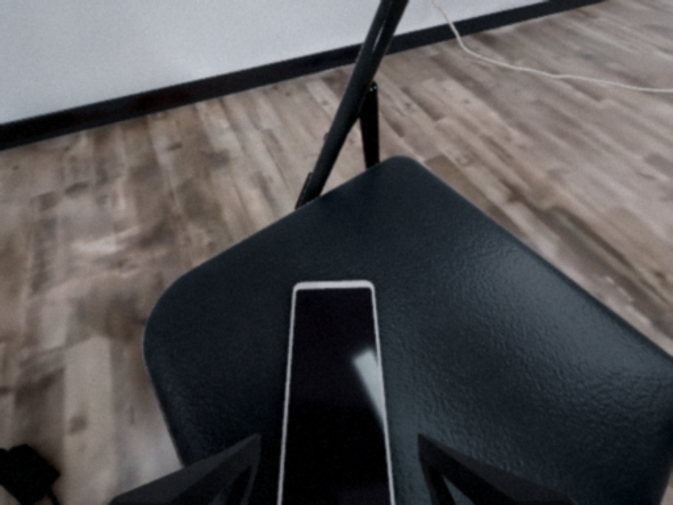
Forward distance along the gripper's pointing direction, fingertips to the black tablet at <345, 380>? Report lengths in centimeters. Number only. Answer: 5.6
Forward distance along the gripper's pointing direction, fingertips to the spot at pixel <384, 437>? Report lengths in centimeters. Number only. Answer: 4.3
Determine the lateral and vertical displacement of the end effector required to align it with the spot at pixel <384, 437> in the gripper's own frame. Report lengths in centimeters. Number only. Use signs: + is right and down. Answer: (3.4, 2.5)
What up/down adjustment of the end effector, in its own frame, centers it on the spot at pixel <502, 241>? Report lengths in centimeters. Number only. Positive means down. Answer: -13.3
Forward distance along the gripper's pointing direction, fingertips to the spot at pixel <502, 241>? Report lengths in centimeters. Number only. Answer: 12.7
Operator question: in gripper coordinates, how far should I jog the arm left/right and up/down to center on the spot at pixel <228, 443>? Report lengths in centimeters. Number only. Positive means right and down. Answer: (-8.2, 2.9)
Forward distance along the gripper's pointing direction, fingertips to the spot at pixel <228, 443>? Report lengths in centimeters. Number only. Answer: 4.3
